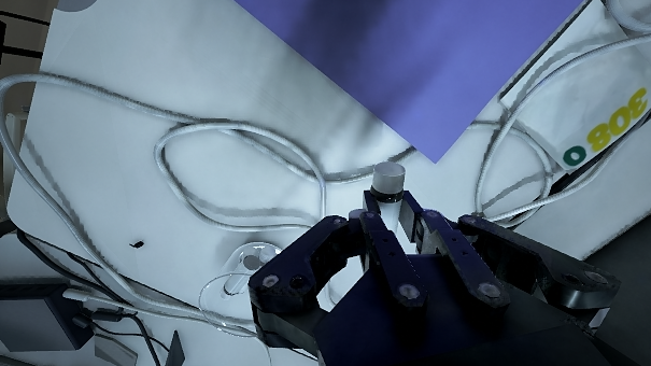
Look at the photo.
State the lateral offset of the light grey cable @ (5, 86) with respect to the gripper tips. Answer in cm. left 38.8cm
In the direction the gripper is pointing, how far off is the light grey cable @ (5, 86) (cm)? 11.7cm
